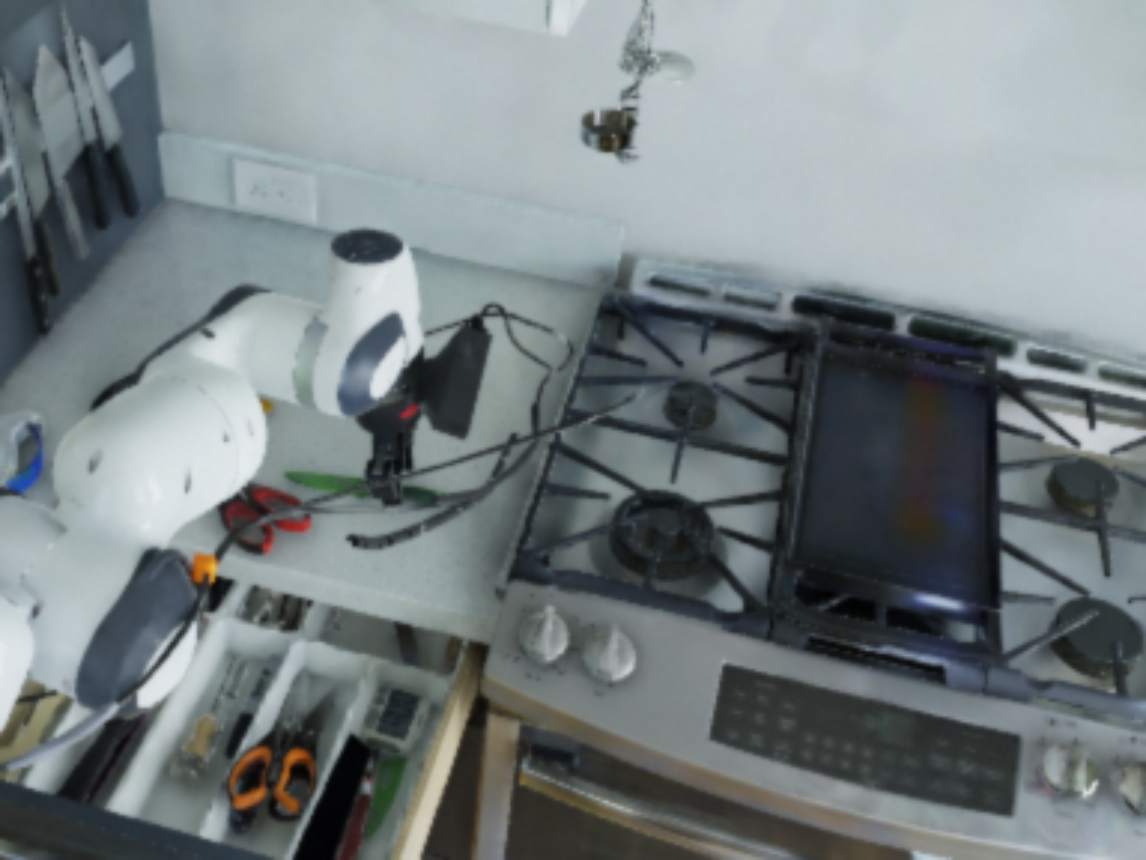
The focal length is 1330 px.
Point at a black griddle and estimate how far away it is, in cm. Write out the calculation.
Position in the image: (926, 491)
Endpoints: (797, 473), (999, 504)
Size in pixels = sqrt((999 - 797)^2 + (504 - 473)^2) = 204 px
True size: about 22.2 cm
Distance = focal length * true size / size in pixels = 1330 * 22.2 / 204 = 144.7 cm
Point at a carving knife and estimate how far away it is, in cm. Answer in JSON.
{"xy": [94, 159], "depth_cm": 169.0}
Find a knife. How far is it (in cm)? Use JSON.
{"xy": [117, 165], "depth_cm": 175.6}
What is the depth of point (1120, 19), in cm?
146.3
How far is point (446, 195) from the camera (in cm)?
182.2
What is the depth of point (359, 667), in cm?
149.9
